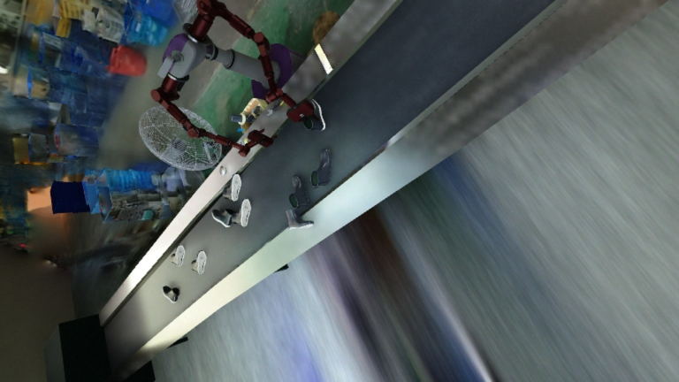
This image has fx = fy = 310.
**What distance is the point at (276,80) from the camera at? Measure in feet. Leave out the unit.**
8.9

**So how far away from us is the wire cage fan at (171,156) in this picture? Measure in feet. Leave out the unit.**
8.6

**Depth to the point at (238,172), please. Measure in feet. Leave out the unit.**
8.7

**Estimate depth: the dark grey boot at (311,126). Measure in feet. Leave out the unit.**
6.5

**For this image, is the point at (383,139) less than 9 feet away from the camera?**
yes

